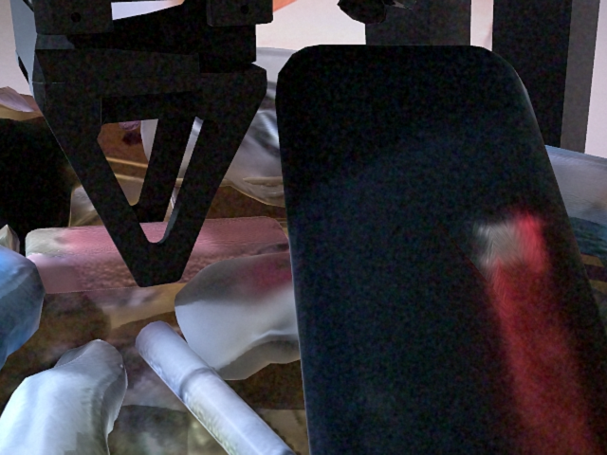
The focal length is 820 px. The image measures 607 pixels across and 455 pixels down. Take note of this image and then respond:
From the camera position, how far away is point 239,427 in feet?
0.77

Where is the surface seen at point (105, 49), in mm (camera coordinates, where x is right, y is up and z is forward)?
(-54, 49, 223)

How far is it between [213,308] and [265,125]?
0.13m

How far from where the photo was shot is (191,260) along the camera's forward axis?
286 mm

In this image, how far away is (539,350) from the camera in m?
0.21

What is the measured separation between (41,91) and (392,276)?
10.7cm

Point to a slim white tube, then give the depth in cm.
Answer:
[225,414], 23.7 cm

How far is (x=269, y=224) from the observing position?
309mm

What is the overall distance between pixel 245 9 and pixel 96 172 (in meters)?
0.07

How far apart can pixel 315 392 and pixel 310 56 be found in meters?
0.11

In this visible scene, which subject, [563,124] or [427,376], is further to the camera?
[563,124]

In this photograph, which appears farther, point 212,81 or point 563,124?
point 563,124

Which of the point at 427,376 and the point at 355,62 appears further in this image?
the point at 355,62

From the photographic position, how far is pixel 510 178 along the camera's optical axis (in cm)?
23.9

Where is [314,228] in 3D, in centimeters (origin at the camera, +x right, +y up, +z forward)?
(0.3, 0.0, 22.9)

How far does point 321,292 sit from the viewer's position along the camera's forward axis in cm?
21.8

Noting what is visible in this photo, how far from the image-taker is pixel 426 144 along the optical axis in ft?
0.80

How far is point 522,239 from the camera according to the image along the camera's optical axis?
0.23m
